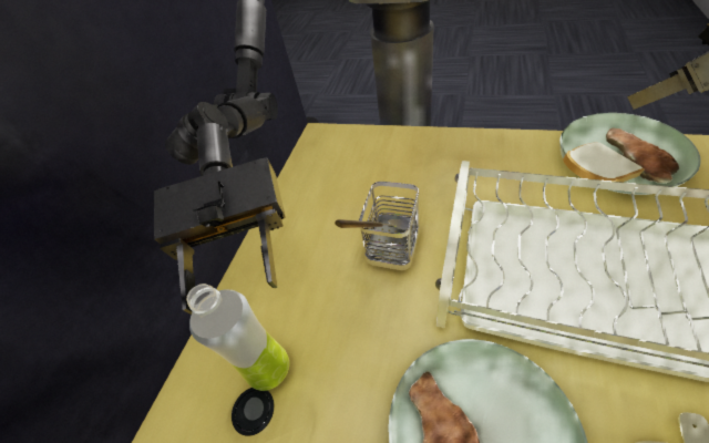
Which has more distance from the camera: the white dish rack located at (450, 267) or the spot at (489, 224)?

the spot at (489, 224)

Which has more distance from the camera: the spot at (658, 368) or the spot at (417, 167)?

the spot at (417, 167)

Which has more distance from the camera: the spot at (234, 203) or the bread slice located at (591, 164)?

the bread slice located at (591, 164)

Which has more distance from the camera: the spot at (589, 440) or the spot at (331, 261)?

the spot at (331, 261)

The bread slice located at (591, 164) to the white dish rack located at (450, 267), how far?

0.372 meters

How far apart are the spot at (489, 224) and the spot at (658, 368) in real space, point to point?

0.278 meters

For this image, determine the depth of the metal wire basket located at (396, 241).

0.585 meters

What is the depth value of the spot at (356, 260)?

0.585 meters

